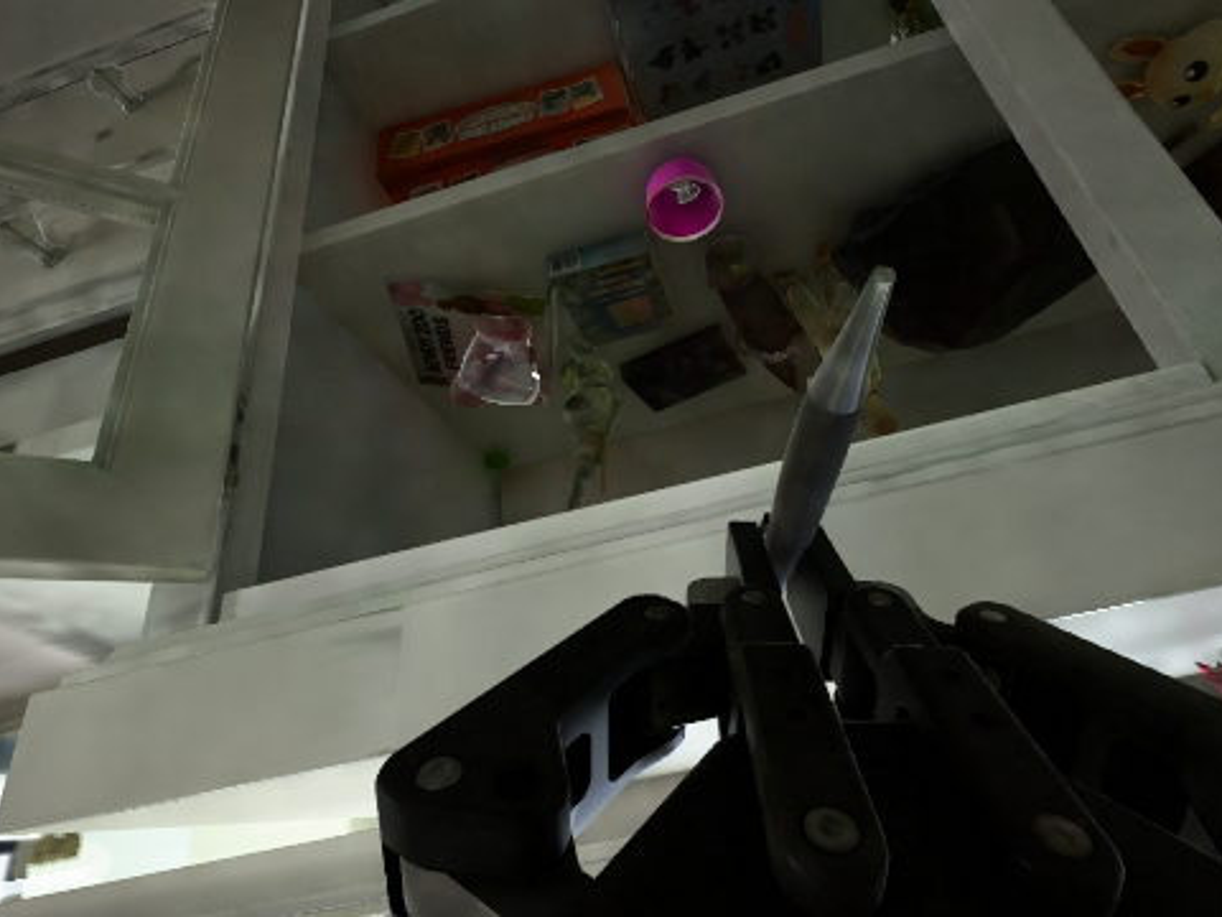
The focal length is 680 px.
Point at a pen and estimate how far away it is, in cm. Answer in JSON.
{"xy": [831, 421], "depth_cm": 10.7}
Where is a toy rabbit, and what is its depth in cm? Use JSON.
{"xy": [1185, 70], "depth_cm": 46.6}
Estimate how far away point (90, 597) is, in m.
0.60
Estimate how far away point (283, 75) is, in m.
0.54
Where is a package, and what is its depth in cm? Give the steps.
Pixel: (446, 347)
Opposite edges: (404, 341), (554, 348)
Apparent span = √((554 − 404)² + (348 − 341)²) = 150 px
True span ≈ 14.3 cm
Distance from the camera = focal length × true span ÷ apparent span = 680 × 14.3 ÷ 150 = 64.8 cm
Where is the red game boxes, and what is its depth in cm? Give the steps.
Pixel: (530, 123)
Opposite edges: (377, 166), (623, 80)
Apparent span = √((623 − 377)² + (166 − 80)²) = 261 px
True span ≈ 27.6 cm
Distance from the camera = focal length × true span ÷ apparent span = 680 × 27.6 ÷ 261 = 71.9 cm
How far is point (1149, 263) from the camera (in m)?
0.33
